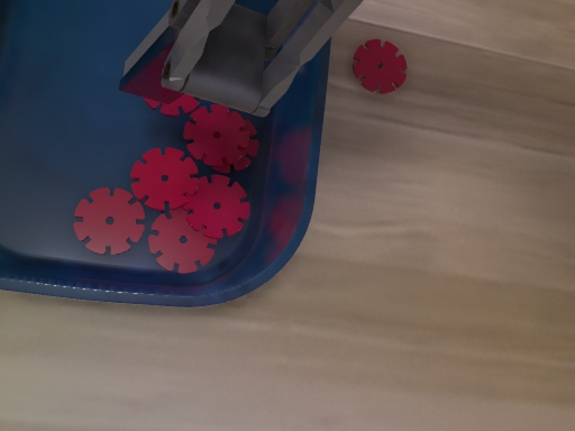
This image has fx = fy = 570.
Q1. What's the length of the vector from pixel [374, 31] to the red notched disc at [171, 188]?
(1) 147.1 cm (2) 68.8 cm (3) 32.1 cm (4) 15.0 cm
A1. (4) 15.0 cm

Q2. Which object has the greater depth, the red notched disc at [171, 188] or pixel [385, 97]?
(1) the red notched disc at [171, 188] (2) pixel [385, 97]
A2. (2) pixel [385, 97]

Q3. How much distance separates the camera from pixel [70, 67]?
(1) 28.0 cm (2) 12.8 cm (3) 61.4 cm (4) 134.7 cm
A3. (1) 28.0 cm

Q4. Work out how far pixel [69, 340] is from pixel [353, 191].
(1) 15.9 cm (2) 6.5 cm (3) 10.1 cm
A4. (1) 15.9 cm

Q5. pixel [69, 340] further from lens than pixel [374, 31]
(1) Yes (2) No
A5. (2) No

